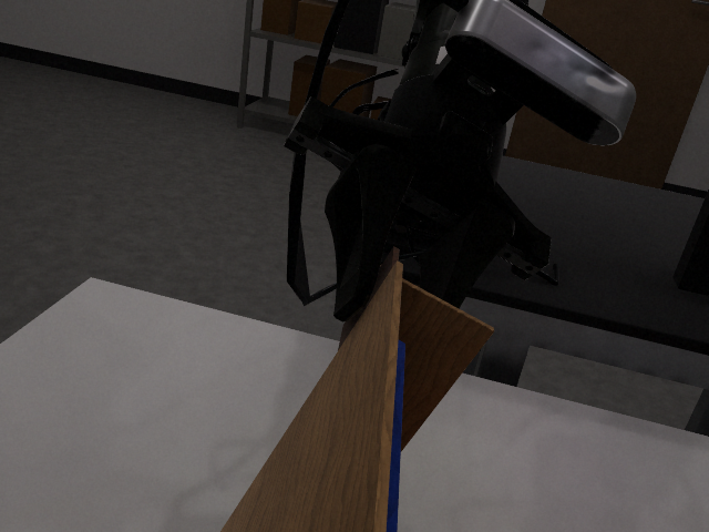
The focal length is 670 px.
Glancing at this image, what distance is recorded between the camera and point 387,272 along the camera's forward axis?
273 mm

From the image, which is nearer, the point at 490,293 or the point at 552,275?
the point at 490,293

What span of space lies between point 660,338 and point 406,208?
35.3 cm

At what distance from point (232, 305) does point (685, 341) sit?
1655 millimetres

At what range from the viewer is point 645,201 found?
3.079ft

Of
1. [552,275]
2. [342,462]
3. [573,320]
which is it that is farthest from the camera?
[552,275]

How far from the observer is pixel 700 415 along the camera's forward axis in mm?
1096

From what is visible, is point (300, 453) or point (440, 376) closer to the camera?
point (300, 453)

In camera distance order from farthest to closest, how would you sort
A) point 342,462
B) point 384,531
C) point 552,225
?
point 552,225 → point 342,462 → point 384,531

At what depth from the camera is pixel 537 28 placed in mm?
279

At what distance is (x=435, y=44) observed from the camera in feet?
1.203

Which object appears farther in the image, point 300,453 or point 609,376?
point 609,376

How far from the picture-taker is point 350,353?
26.0 cm

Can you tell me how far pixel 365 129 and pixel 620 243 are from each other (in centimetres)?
55.1

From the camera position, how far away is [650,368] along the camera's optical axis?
0.620 metres

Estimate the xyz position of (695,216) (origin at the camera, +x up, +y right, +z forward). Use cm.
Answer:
(6.6, 45.9, 91.0)

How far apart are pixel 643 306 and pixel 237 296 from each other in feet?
5.425

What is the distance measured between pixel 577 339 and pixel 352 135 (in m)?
0.391

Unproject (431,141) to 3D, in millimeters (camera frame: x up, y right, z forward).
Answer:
(58, 36, 313)

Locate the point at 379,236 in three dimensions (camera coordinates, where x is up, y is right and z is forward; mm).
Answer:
(13, 11, 289)

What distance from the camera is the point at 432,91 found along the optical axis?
0.332m

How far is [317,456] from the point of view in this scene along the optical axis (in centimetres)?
22.6
